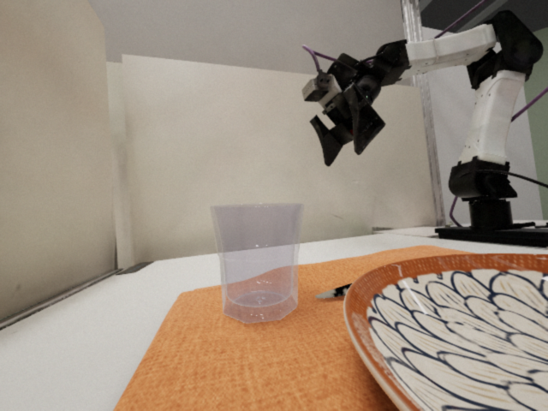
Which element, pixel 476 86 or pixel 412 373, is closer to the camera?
pixel 412 373

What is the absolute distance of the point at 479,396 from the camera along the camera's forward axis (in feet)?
0.260

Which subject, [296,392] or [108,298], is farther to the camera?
[108,298]

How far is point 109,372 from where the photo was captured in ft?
0.412

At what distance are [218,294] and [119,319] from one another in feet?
0.309

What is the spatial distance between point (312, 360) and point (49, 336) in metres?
0.229

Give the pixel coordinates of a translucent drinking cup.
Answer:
[269,264]

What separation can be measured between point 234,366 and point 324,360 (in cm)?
4.8

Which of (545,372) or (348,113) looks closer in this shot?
(545,372)

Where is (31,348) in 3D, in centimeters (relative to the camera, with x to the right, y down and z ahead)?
(-19.2, 11.3, 16.3)

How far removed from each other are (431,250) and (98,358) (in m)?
0.361

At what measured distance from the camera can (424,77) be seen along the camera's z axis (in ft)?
2.835

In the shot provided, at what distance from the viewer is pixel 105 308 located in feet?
0.755

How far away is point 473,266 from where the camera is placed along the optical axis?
16.0 cm

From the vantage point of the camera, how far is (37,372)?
13.3 cm

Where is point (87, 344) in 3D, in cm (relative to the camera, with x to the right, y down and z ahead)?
(-14.4, 10.8, 16.0)

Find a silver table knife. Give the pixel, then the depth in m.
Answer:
(339, 293), 0.192 m

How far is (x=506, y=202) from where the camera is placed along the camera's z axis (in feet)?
1.350

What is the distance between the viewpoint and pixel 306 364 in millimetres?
109
